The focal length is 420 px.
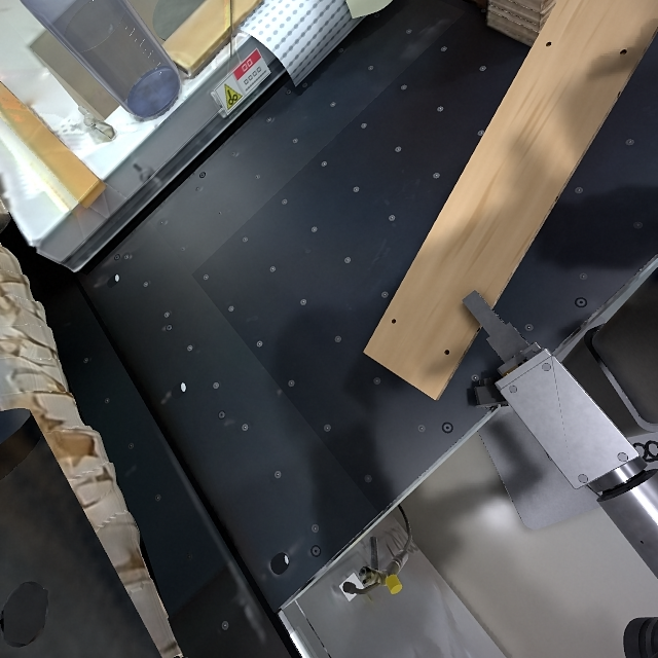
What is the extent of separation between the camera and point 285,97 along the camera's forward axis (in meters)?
0.701

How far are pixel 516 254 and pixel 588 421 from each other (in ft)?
0.541

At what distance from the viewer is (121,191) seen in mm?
647

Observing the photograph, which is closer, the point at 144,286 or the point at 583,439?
the point at 583,439

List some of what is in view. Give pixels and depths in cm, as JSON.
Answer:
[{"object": "blue water bottle", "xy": [142, 72], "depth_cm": 55.6}, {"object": "wood board", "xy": [544, 98], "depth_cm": 38.2}, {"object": "orange wood strip", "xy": [69, 163], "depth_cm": 62.3}]

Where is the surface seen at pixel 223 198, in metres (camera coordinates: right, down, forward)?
(-0.170, -0.209, 0.674)

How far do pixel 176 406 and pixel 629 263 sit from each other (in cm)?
58.2

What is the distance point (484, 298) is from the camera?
38.5 cm

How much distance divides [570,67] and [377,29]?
16.64 inches

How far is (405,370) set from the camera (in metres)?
0.416

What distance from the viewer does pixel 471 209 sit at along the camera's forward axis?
404mm

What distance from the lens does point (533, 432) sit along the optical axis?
11.22 inches

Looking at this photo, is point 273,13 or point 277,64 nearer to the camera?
point 273,13

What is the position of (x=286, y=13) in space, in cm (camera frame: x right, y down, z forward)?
(-6.2, -45.5, 60.5)

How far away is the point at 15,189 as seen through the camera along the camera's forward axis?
67.6 centimetres

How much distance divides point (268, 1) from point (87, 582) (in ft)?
2.489

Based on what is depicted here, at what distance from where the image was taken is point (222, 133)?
27.53 inches
